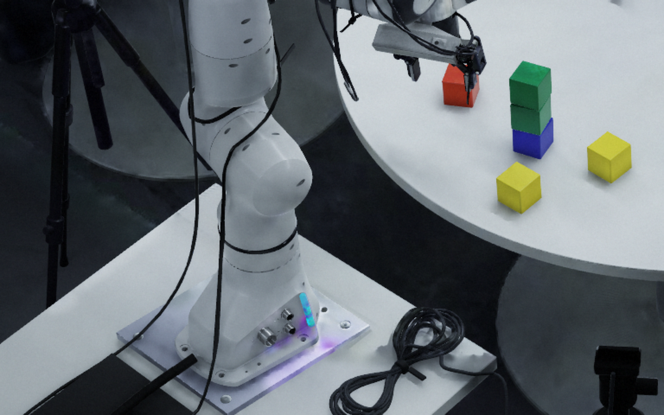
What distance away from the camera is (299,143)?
4627mm

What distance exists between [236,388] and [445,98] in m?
0.682

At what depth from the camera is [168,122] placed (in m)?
4.706

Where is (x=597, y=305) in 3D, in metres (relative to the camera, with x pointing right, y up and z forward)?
(0.511, -0.189, 4.179)

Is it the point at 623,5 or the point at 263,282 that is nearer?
the point at 263,282

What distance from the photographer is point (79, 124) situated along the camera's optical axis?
474.1cm

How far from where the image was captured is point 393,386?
3123 mm

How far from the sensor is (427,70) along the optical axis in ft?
11.923

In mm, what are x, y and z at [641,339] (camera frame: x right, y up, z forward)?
(583, -249, 4099)

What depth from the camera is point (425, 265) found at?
4338 mm

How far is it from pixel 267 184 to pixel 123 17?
2170 millimetres

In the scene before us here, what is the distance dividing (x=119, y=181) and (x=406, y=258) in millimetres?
672

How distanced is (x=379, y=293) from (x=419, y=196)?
222mm

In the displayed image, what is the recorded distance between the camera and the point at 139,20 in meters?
4.985

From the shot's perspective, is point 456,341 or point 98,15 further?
point 98,15

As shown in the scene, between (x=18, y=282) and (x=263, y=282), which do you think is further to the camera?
(x=18, y=282)

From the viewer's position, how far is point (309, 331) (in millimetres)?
3188
